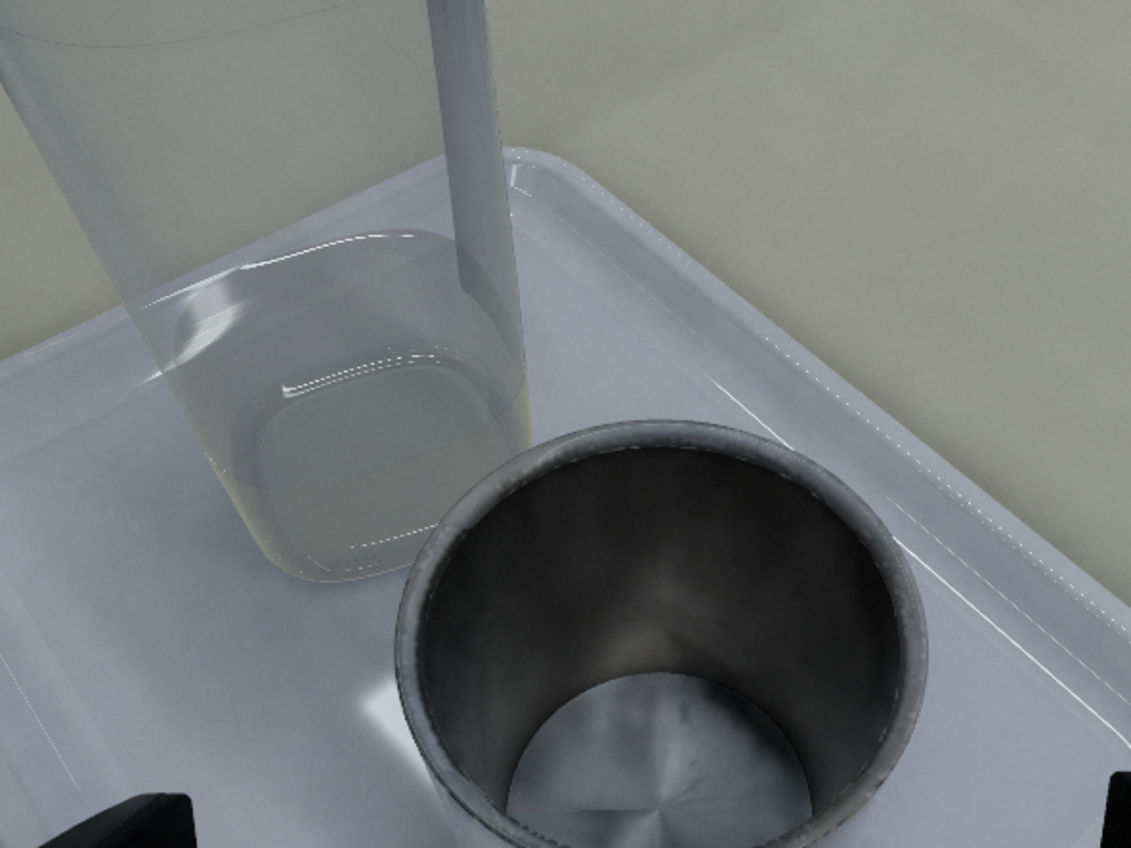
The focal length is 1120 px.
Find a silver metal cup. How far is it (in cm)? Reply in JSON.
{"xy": [688, 734], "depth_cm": 20.9}
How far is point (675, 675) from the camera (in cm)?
21.6
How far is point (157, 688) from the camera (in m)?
0.227
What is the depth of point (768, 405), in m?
0.273
